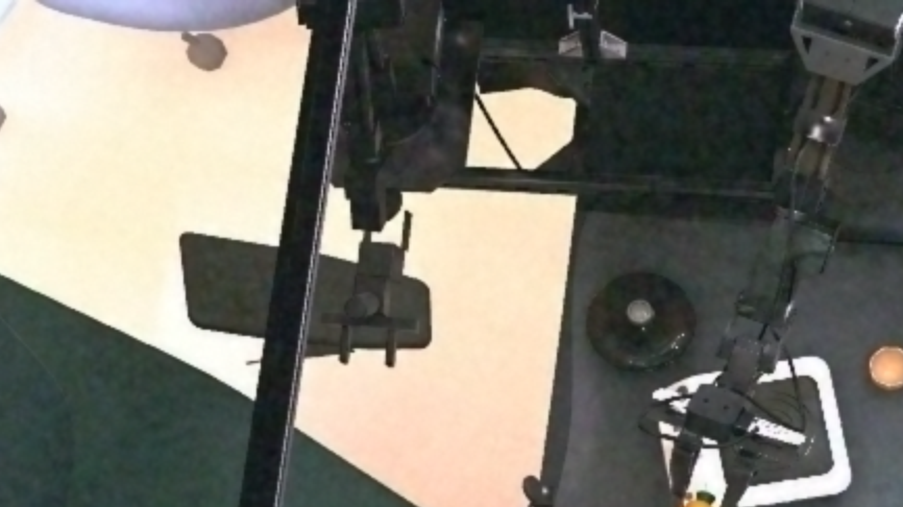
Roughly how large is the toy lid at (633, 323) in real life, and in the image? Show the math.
Real size ~ 11.7 cm
Edges: (586, 323), (696, 323)
Size in the image = 696 - 586 = 110 px
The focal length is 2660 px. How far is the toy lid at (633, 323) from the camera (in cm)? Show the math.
Depth = focal length * real size / size in the image = 2660 * 11.7 / 110 = 282.9 cm
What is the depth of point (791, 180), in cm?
248.6
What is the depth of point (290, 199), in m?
1.49
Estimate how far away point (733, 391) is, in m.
2.54
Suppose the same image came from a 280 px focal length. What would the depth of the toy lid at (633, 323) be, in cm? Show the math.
Depth = focal length * real size / size in the image = 280 * 11.7 / 110 = 29.8 cm
